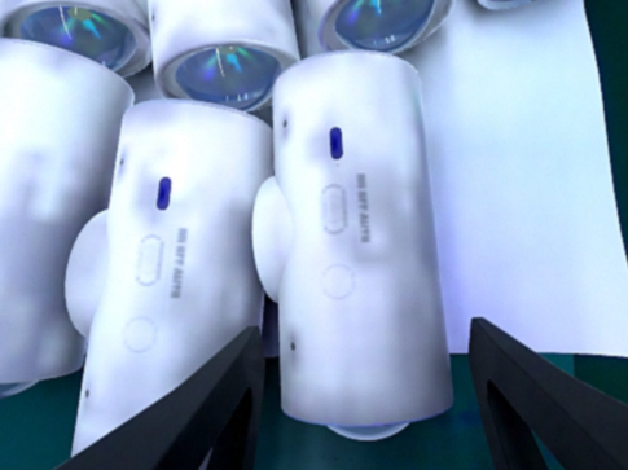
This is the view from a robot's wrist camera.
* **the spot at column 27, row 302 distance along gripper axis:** 0.3 inches
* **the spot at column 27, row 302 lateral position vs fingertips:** 3.6 inches left
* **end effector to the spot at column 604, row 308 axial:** 1.3 inches
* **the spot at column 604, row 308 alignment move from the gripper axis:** 3.3 inches right, 0.6 inches down
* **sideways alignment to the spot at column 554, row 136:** 2.8 inches right
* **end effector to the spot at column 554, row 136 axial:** 2.8 inches
